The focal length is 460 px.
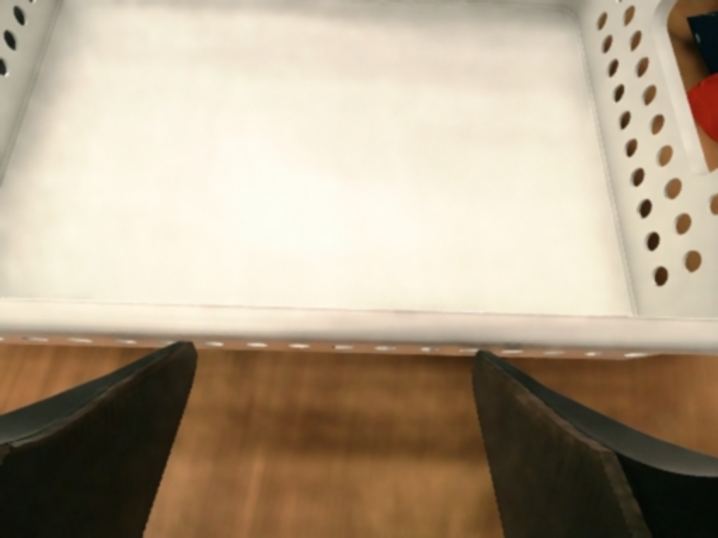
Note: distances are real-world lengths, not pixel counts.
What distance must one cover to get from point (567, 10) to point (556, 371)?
19.3 centimetres

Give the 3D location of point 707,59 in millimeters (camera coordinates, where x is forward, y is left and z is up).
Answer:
(234, -177, 106)

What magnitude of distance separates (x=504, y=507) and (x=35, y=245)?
19.7 centimetres

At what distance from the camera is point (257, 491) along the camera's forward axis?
0.163m

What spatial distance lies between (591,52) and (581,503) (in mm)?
225

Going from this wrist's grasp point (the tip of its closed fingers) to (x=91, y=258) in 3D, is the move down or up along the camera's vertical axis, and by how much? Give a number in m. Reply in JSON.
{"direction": "up", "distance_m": 0.026}

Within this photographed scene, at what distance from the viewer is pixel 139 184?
20.2 centimetres

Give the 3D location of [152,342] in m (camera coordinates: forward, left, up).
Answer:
(0.160, 0.072, -0.026)

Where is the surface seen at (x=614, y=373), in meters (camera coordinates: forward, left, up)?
(0.184, -0.102, -0.042)

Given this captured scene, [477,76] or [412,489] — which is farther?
[477,76]

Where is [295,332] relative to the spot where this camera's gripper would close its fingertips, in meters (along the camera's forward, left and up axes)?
(-0.040, 0.007, 0.008)

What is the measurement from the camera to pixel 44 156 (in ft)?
0.671

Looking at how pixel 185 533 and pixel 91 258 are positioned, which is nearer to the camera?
pixel 185 533

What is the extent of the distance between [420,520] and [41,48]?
10.55 inches

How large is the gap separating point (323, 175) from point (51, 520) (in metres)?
0.158

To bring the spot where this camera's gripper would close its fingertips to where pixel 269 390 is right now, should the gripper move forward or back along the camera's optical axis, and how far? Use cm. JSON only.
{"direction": "forward", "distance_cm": 3.3}

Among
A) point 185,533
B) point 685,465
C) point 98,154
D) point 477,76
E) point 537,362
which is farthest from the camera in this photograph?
point 477,76

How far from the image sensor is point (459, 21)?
0.244 meters

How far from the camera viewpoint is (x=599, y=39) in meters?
0.224

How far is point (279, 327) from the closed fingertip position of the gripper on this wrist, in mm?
43

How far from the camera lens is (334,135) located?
215 mm

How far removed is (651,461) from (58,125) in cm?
24.8

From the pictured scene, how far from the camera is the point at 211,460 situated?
166 millimetres

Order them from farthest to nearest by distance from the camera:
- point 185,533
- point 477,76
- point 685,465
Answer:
point 477,76 > point 185,533 > point 685,465

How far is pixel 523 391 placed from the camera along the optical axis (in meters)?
0.107

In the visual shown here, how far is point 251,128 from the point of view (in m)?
0.215
